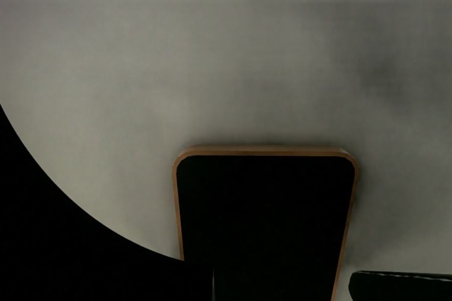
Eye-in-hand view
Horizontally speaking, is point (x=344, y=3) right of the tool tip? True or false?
True
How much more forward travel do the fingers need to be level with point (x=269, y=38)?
About 1.1 cm, forward only.
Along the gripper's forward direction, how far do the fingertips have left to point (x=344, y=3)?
Around 1.1 cm forward.
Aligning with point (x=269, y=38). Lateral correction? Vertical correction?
You'd go 0.2 cm right and 9.6 cm up.
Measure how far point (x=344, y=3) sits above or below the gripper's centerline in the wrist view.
Roughly 10.7 cm up.
